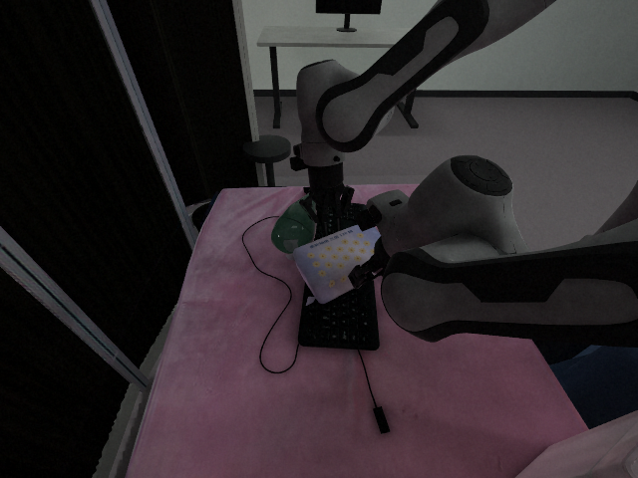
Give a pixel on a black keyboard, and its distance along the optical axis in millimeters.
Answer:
[353, 328], 581 millimeters

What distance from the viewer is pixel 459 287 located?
0.825ft

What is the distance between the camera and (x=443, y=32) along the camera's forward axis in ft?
1.189

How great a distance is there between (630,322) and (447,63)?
1.165 feet

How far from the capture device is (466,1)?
1.135 ft

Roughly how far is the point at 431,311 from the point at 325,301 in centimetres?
34.6

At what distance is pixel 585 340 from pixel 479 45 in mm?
375

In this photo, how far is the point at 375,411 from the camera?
48.6 centimetres

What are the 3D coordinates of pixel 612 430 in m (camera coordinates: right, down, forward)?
(0.329, 0.215, 0.332)

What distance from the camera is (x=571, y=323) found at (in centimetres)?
19.0

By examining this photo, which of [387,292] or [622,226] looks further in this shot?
[387,292]

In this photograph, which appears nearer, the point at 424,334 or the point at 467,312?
the point at 467,312

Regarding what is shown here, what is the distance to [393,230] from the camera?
0.428m

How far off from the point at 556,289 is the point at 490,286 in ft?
0.138

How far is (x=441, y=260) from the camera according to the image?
11.32 inches

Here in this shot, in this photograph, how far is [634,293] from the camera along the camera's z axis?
0.533 feet

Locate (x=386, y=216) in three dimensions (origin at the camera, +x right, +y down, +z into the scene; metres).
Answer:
(0.101, -0.034, 0.445)

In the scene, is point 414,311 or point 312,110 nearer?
point 414,311
